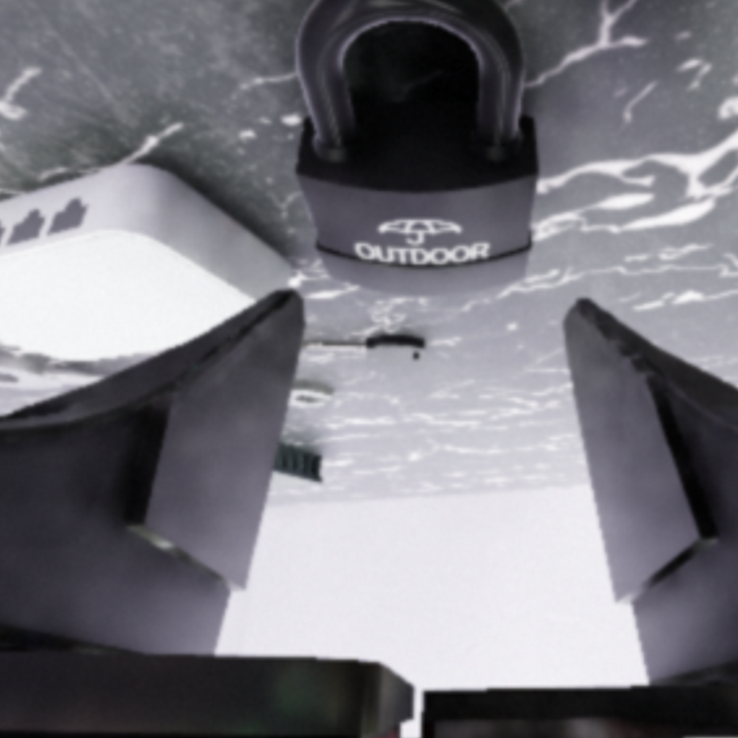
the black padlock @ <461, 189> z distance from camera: 4.5 inches
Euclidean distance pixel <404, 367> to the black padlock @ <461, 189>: 7.9 inches
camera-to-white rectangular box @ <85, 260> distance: 6.6 inches
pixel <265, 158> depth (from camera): 6.0 inches
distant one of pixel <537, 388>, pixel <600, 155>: pixel <537, 388>
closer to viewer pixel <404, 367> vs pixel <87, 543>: pixel <87, 543>
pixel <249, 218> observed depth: 7.2 inches
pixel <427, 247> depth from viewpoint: 5.4 inches
